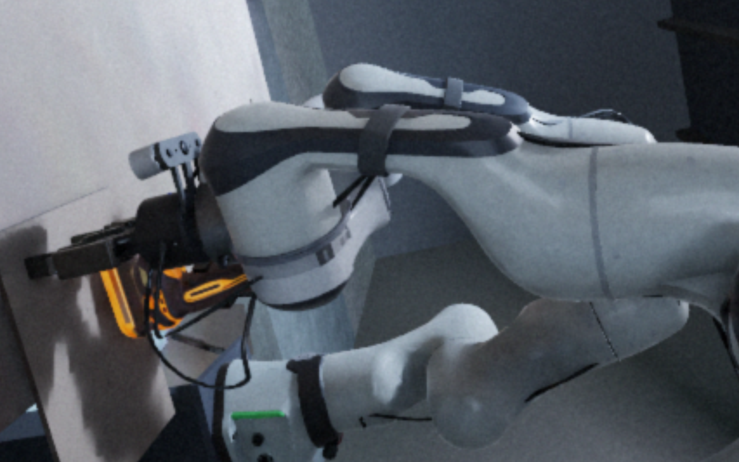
camera to the spot at (550, 186) distance pls
I need it in metres. No need to be exact.

0.54

Checking: how far is the spot at (727, 318) from my camera right now in metres? No need to be exact.

0.52

How much distance separates the camera from the spot at (427, 118) in metres? No need to be exact.

0.58

What is the depth value of the spot at (309, 235) in metres? No need to be exact.

0.63

What's the length of the vector from the spot at (649, 261) to the spot at (427, 118) in metres? No need to be exact.

0.18

What's the range from the camera to the spot at (649, 261) in metres? No need to be exact.

0.52

How far does the spot at (550, 186) sit from the spot at (241, 37) in metres? No need to be exact.

1.28

